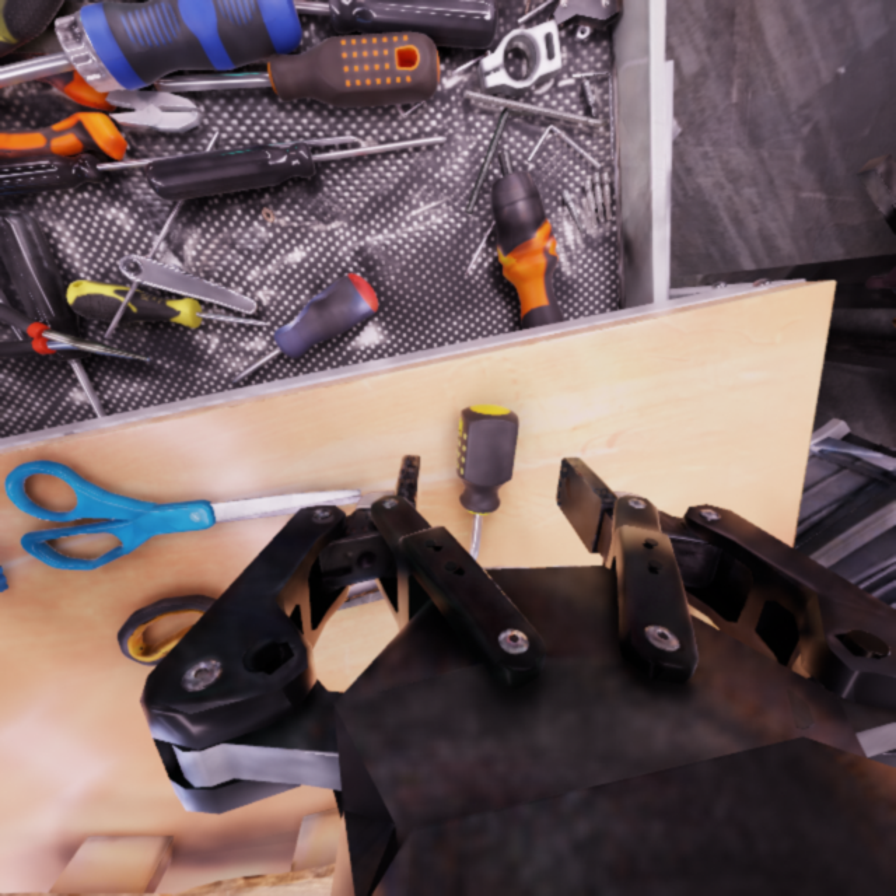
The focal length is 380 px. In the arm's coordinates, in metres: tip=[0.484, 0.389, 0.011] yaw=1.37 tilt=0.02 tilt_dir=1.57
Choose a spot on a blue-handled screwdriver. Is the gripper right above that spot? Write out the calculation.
Blue-handled screwdriver: pixel (164, 48)
Spot straight below the gripper: (476, 446)
Offset right in the image ≈ -0.175 m
Offset up in the image ≈ 0.201 m
Image right, in the arm's axes = (cos(yaw), sin(yaw)) = (cos(1.37), sin(1.37)) = (0.199, 0.980)
Image up, in the arm's axes = (-sin(yaw), cos(yaw)) = (-0.980, 0.199)
Move = offset right * image right + offset up * image up = -0.175 * (0.199, 0.980) + 0.201 * (-0.980, 0.199) = (-0.232, -0.132) m
New position = tip + move = (0.484, 0.389) + (-0.232, -0.132) = (0.252, 0.257) m
Distance to move = sqrt((-0.232)^2 + (-0.132)^2) = 0.267 m
Lined up (within 0.02 m)? 0.267 >= 0.02, so no
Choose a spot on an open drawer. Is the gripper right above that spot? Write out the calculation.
Open drawer: pixel (651, 132)
Spot straight below the gripper: (476, 446)
Offset right in the image ≈ 0.120 m
Offset up in the image ≈ 0.174 m
Image right, in the arm's axes = (cos(yaw), sin(yaw)) = (cos(1.37), sin(1.37)) = (0.199, 0.980)
Image up, in the arm's axes = (-sin(yaw), cos(yaw)) = (-0.980, 0.199)
Move = offset right * image right + offset up * image up = 0.120 * (0.199, 0.980) + 0.174 * (-0.980, 0.199) = (-0.147, 0.152) m
New position = tip + move = (0.484, 0.389) + (-0.147, 0.152) = (0.337, 0.541) m
Distance to move = sqrt((-0.147)^2 + 0.152^2) = 0.211 m
Lined up (within 0.02 m)? 0.211 >= 0.02, so no
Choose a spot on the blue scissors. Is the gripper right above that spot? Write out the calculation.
Blue scissors: pixel (93, 503)
Spot straight below the gripper: (476, 446)
Offset right in the image ≈ -0.210 m
Offset up in the image ≈ -0.041 m
Image right, in the arm's axes = (cos(yaw), sin(yaw)) = (cos(1.37), sin(1.37)) = (0.199, 0.980)
Image up, in the arm's axes = (-sin(yaw), cos(yaw)) = (-0.980, 0.199)
Move = offset right * image right + offset up * image up = -0.210 * (0.199, 0.980) + (-0.041) * (-0.980, 0.199) = (-0.002, -0.214) m
New position = tip + move = (0.484, 0.389) + (-0.002, -0.214) = (0.482, 0.175) m
Distance to move = sqrt((-0.002)^2 + (-0.214)^2) = 0.214 m
Lined up (within 0.02 m)? 0.214 >= 0.02, so no
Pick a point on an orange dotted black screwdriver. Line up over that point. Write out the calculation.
Orange dotted black screwdriver: pixel (399, 55)
Spot straight below the gripper: (476, 446)
Offset right in the image ≈ -0.041 m
Offset up in the image ≈ 0.210 m
Image right, in the arm's axes = (cos(yaw), sin(yaw)) = (cos(1.37), sin(1.37)) = (0.199, 0.980)
Image up, in the arm's axes = (-sin(yaw), cos(yaw)) = (-0.980, 0.199)
Move = offset right * image right + offset up * image up = -0.041 * (0.199, 0.980) + 0.210 * (-0.980, 0.199) = (-0.214, 0.002) m
New position = tip + move = (0.484, 0.389) + (-0.214, 0.002) = (0.270, 0.391) m
Distance to move = sqrt((-0.214)^2 + 0.002^2) = 0.214 m
Lined up to begin with (within 0.02 m)? 0.214 >= 0.02, so no
